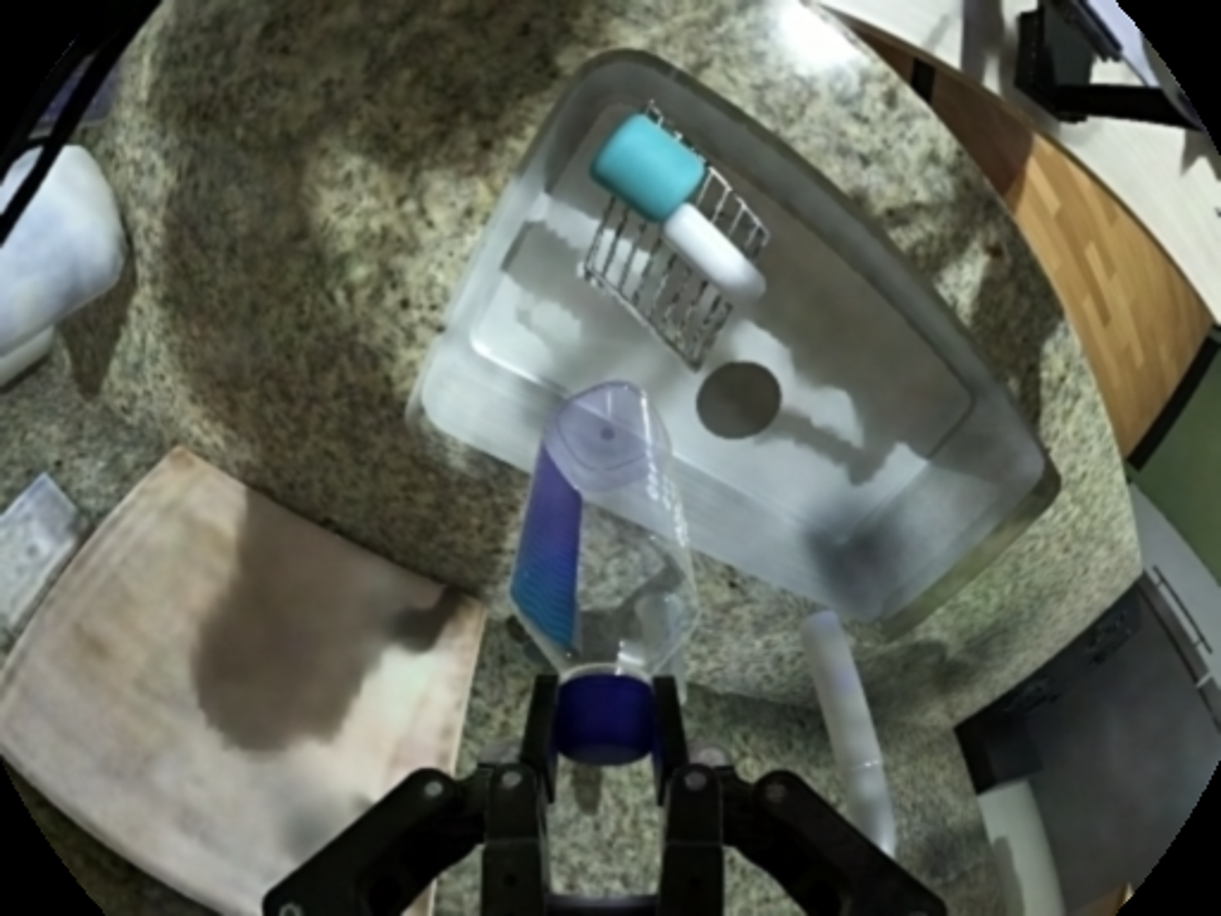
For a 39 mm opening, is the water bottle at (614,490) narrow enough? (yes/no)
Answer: No.
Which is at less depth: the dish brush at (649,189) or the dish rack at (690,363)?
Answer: The dish brush.
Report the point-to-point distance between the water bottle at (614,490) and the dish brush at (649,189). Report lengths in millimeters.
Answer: 174 mm.
